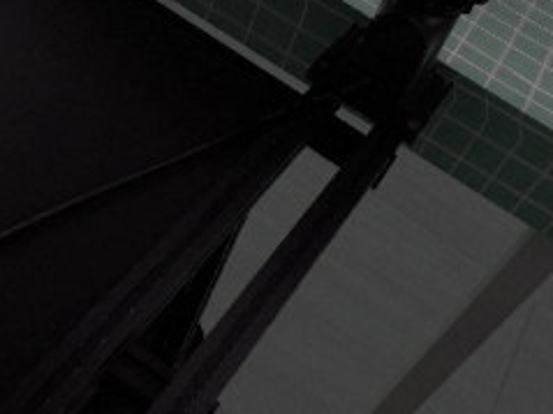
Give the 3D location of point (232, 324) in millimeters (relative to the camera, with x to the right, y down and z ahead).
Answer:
(-31, 84, 568)

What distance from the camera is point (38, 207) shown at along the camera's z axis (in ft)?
2.000

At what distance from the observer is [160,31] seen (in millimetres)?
789

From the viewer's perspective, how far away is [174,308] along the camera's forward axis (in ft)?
2.779

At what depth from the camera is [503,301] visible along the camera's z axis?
1.048m

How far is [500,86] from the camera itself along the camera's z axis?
0.844 metres

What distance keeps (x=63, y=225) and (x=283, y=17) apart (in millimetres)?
409

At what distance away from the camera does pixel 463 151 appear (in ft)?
2.914

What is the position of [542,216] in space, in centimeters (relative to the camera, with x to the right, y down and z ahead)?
(30.0, 1.1, 88.8)

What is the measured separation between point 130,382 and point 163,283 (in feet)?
0.239

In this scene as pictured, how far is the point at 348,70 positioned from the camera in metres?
0.752

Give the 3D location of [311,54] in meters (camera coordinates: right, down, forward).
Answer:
(0.040, -0.175, 0.911)

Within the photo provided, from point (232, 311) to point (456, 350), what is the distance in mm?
652

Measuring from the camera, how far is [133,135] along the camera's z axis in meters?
0.688

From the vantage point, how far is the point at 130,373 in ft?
1.813
